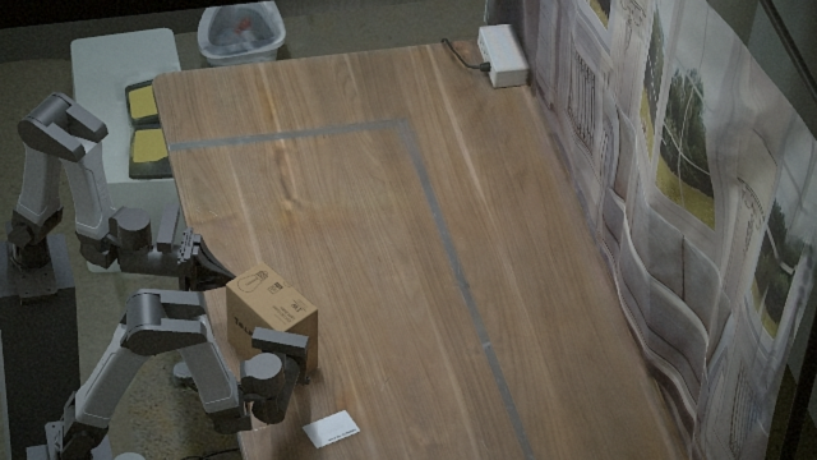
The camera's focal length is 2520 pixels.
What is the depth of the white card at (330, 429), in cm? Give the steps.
True size ~ 8.6 cm
Edge pixels: (309, 438), (353, 420)
Size in the image = sqrt((353 - 309)**2 + (438 - 420)**2) = 48 px
Distance = focal length * true size / size in the image = 2520 * 8.6 / 48 = 451.5 cm
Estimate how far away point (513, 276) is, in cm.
465.3
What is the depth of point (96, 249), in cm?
440.7
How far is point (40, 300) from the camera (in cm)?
455.0
